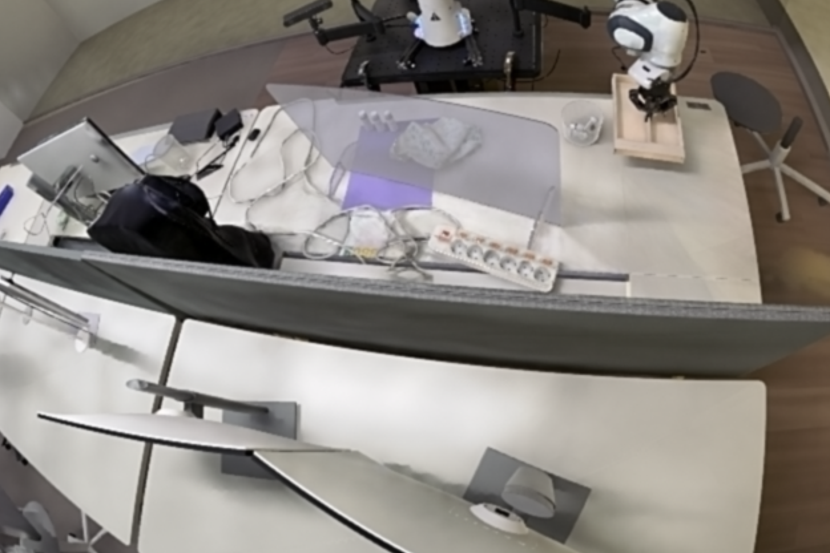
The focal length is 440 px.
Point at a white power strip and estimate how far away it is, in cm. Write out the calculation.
Position in the image: (494, 261)
Edges: (424, 233), (555, 277)
Span in the image = √((555 - 424)² + (277 - 233)²) = 138 px
Actual span ≈ 34.0 cm
Distance = focal length × actual span / span in the image = 440 × 34.0 / 138 = 108.4 cm
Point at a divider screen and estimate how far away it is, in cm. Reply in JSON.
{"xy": [483, 161], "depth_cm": 92.5}
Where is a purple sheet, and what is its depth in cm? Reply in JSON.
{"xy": [363, 190], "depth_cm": 123.1}
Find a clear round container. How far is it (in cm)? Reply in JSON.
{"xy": [579, 116], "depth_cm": 117.2}
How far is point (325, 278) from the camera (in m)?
0.66
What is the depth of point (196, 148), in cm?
153.3
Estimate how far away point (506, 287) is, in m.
1.02
